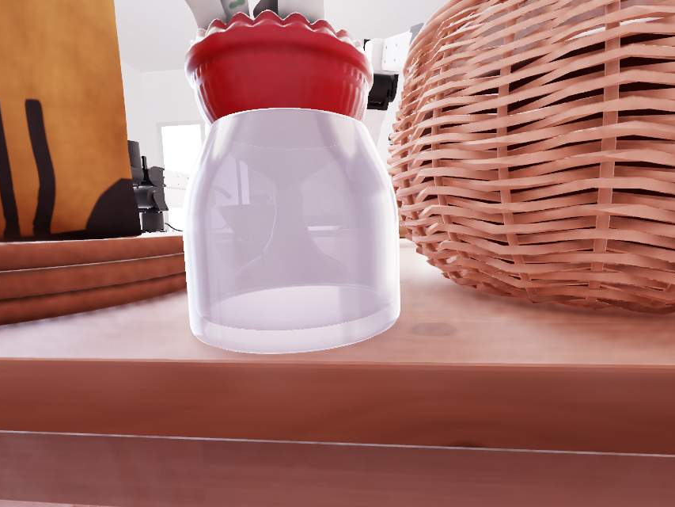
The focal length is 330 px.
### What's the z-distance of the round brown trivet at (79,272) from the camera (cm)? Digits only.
14.6

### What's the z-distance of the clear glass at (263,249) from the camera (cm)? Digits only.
8.9

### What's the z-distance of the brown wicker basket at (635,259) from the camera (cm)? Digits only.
9.7

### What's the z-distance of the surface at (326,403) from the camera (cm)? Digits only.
8.8

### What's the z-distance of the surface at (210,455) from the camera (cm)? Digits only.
15.1

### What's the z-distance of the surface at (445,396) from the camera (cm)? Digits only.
8.4

